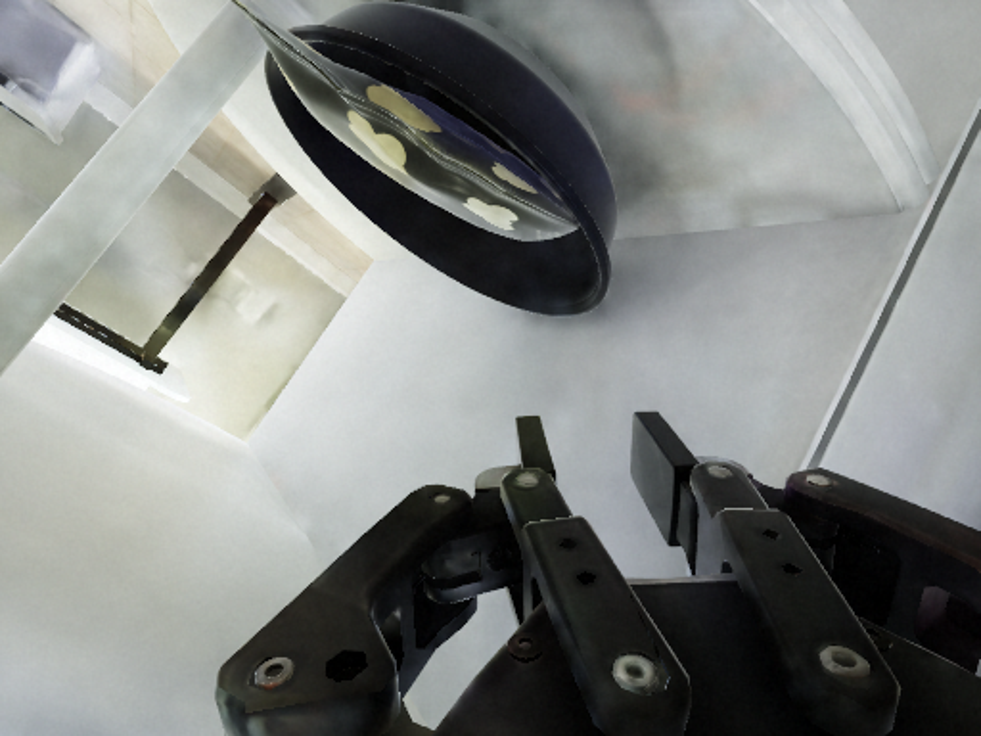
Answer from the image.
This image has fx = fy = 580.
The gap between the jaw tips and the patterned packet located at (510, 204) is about 0.074 m.
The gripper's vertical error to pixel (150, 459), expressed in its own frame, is 0.080 m down.
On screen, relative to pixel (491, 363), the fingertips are lower.
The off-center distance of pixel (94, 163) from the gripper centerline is 0.226 m left.
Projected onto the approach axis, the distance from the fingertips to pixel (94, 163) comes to 0.161 m.
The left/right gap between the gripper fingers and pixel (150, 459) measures 0.226 m left.
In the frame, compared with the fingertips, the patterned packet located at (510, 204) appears higher.
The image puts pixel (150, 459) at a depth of 0.345 m.
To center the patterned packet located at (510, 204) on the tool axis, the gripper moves 0.022 m left and 0.068 m up.
